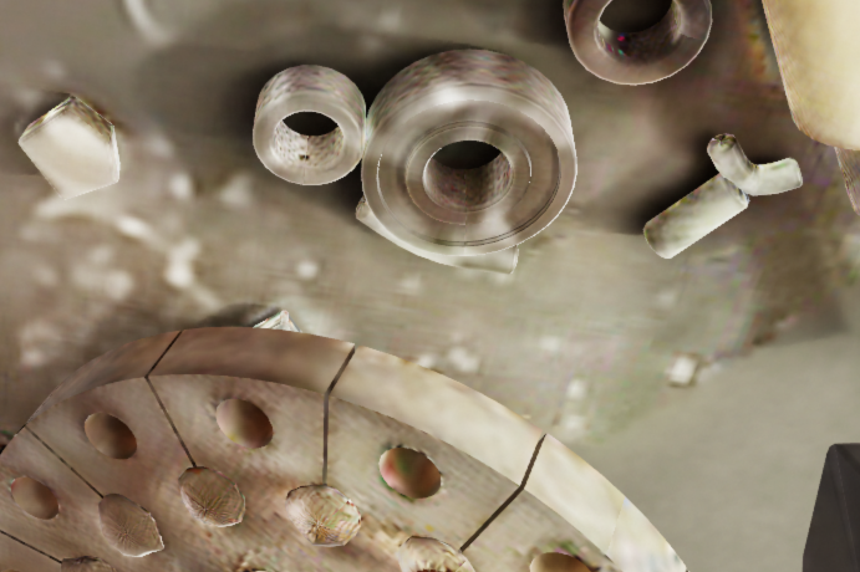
the bearing - width (centimeters): 3
the bearing depth (from camera) (centimeters): 21
